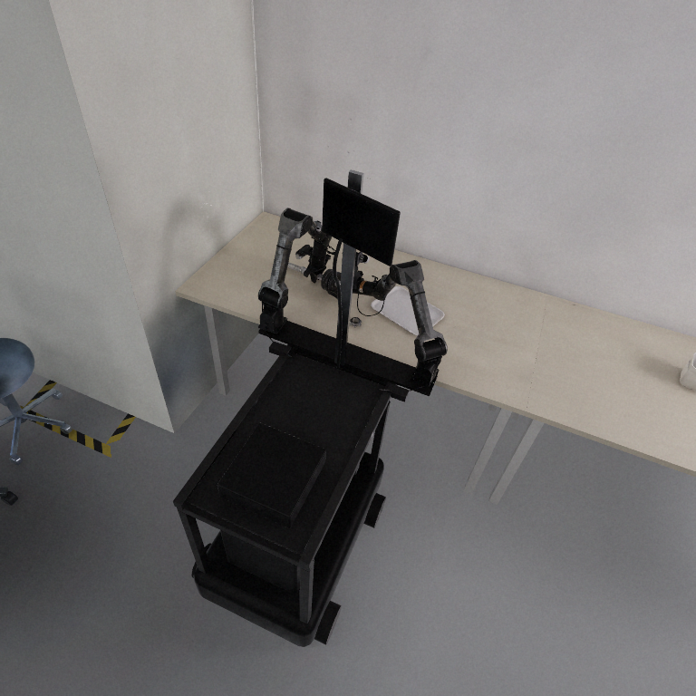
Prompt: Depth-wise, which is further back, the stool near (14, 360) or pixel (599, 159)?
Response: The stool near (14, 360)

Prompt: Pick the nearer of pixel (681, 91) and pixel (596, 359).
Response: Pixel (681, 91)

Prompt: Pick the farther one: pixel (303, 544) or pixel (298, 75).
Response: Pixel (298, 75)

